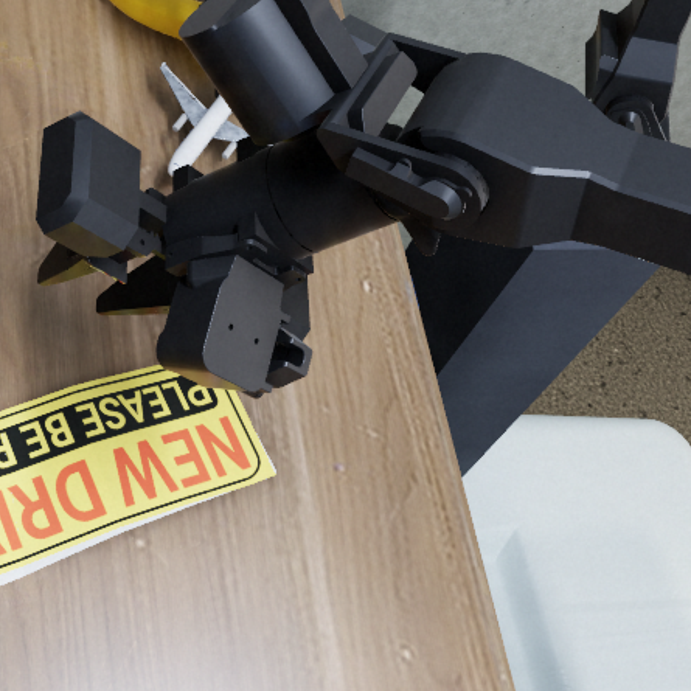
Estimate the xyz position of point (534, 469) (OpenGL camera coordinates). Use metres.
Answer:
(0.233, -0.151, -1.433)

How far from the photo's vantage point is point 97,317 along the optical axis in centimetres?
76.4

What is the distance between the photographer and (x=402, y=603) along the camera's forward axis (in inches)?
28.75

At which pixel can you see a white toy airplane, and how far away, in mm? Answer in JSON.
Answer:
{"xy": [190, 151], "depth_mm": 813}

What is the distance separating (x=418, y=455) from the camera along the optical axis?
79.0cm

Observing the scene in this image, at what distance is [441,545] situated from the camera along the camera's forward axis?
76.0cm

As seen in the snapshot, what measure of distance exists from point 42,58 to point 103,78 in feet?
0.166

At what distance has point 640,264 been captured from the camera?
39.09 inches

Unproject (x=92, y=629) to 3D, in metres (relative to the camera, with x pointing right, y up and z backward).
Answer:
(-0.147, -0.163, -0.659)

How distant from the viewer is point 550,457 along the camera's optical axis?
4.758 ft

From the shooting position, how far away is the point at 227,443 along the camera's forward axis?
0.744m

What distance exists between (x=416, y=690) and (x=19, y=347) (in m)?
0.331

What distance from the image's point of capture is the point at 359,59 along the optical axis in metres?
0.483

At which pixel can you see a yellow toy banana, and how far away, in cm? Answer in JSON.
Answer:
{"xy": [166, 11], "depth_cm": 89.5}
